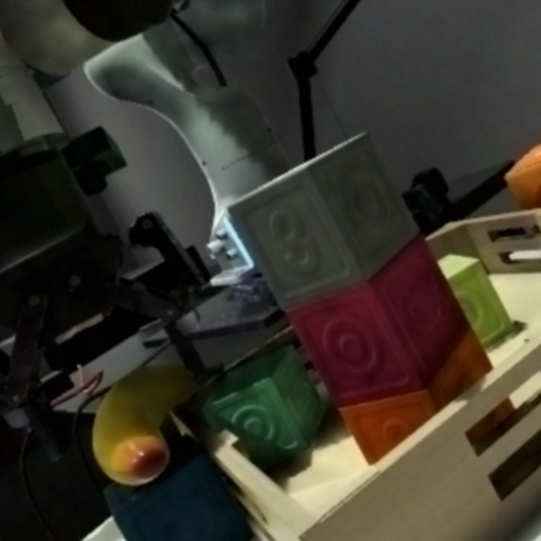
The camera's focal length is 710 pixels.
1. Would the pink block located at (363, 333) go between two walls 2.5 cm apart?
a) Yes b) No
b
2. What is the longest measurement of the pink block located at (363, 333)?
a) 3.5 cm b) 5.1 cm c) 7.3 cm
c
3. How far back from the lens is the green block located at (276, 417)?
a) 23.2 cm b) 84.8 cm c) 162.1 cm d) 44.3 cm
d
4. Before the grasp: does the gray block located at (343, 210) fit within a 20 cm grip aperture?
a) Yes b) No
a
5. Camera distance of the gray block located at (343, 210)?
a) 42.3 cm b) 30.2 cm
b
